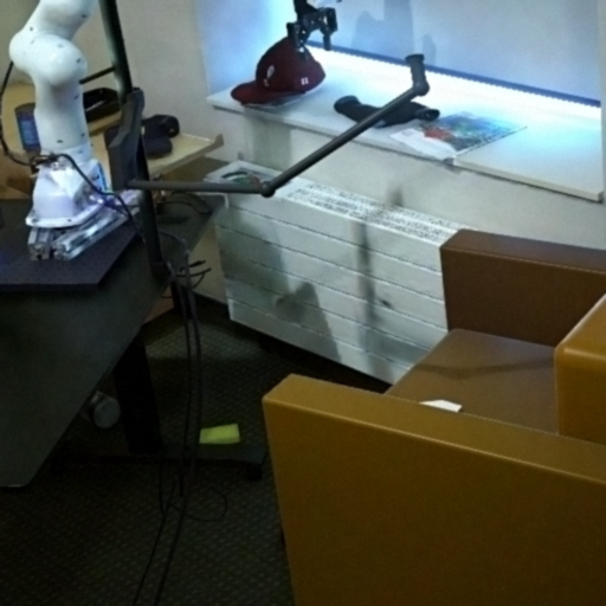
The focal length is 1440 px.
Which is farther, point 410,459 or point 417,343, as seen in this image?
point 417,343

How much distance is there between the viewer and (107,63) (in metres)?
4.283

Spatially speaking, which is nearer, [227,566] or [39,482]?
[227,566]

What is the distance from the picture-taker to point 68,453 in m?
3.746

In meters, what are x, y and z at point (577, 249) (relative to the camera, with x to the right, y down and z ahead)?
(0.577, -0.113, 3.040)

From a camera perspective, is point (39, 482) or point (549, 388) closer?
point (549, 388)

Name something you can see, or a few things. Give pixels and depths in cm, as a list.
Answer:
- maroon cap (285, 75): 380.0 cm
- printed magazine (461, 139): 343.8 cm

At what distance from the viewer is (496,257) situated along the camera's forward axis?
306.7 cm

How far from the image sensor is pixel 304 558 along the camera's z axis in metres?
2.800

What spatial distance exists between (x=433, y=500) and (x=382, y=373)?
1.172 metres

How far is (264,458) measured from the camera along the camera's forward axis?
11.961ft

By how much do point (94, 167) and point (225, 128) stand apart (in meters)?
0.804

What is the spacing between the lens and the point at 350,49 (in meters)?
4.010

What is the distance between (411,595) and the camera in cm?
267.6

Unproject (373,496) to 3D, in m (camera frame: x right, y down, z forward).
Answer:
(0.127, 0.350, 2.613)

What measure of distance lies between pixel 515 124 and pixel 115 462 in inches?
52.13

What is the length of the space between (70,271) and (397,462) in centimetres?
93.7

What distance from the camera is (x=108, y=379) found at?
13.885ft
